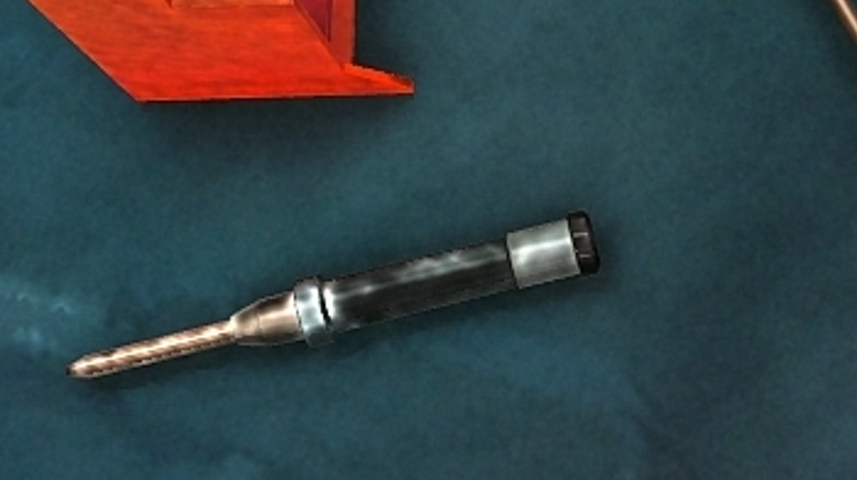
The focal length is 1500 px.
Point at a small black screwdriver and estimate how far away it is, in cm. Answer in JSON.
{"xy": [571, 251], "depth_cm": 29.6}
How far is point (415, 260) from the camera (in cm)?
29.9
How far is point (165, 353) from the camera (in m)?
0.297
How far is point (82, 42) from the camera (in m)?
0.286
